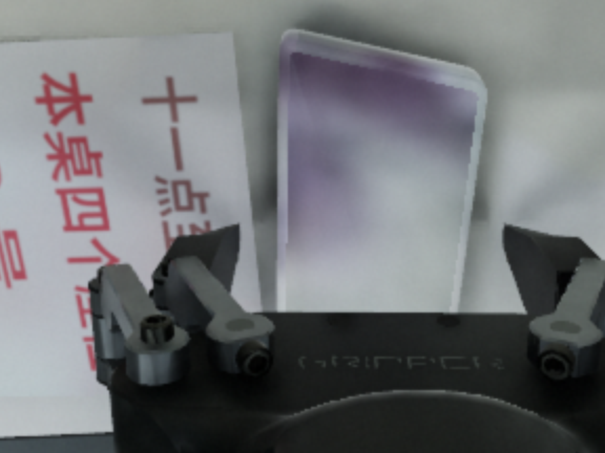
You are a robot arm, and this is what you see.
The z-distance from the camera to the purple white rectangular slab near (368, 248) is 0.220 m.
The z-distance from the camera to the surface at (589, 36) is 0.205 m.
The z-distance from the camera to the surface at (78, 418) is 0.277 m.
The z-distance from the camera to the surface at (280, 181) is 0.212 m.
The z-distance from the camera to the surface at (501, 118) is 0.217 m.
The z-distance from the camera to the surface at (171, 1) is 0.205 m.
